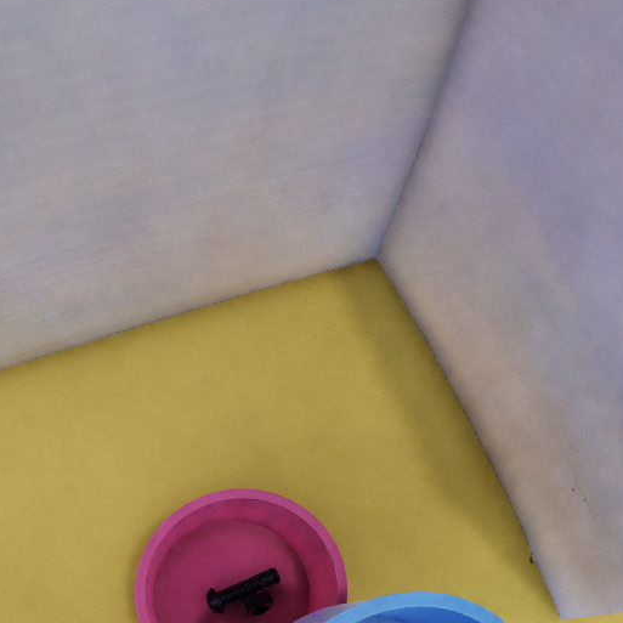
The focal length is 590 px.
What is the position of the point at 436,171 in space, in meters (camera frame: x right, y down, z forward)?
(0.061, -0.066, 0.276)

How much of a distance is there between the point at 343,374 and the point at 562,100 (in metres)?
0.184

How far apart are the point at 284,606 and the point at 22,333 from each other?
18.2 centimetres

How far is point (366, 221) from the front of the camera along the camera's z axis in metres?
0.320

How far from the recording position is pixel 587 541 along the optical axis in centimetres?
24.1

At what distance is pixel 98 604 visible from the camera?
0.236 metres

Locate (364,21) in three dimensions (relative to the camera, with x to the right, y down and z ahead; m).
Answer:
(0.023, -0.105, 0.198)

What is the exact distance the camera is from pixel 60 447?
0.269 meters

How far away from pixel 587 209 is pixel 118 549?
0.805 ft

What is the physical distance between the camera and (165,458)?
278 millimetres

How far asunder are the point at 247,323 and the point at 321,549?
140 millimetres

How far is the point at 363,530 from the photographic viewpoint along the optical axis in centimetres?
27.9

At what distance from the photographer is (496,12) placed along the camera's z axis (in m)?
0.199

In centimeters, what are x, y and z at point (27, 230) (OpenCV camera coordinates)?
(-10.9, -3.2, 20.8)

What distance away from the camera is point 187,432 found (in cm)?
28.6

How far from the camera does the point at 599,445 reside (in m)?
0.224
